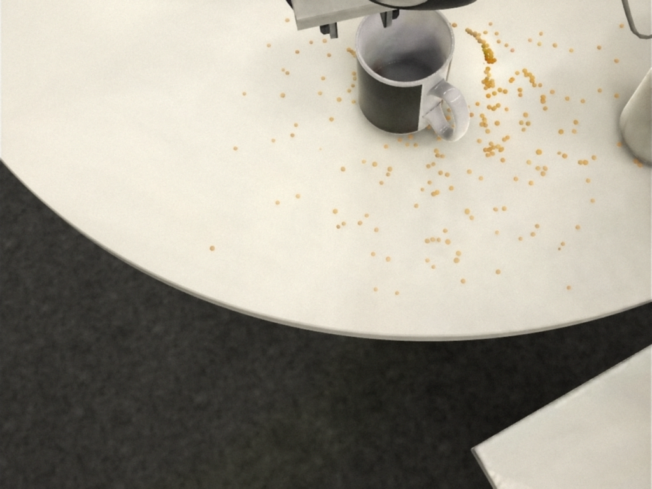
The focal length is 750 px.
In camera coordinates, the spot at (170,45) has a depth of seven hundred ninety millimetres.
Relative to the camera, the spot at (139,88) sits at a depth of seven hundred seventy-seven millimetres.
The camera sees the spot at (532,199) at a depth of seven hundred sixteen millimetres.
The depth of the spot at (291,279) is seven hundred six millimetres.
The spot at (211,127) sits seven hundred fifty-nine millimetres from the camera.
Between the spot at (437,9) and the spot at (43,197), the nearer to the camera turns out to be the spot at (437,9).
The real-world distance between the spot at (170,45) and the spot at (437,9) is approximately five hundred eleven millimetres.
